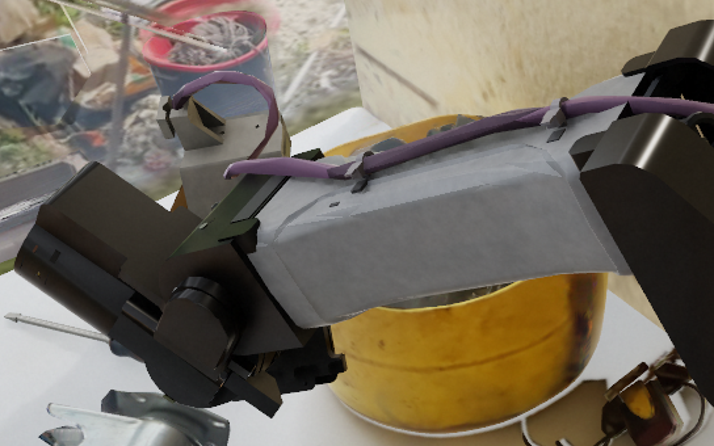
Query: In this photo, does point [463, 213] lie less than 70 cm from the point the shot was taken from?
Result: Yes
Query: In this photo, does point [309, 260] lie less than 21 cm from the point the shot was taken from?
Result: No
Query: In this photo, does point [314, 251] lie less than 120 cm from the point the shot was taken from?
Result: Yes
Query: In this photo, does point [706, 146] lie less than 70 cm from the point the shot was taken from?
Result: Yes
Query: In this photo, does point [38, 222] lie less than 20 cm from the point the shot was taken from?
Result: No
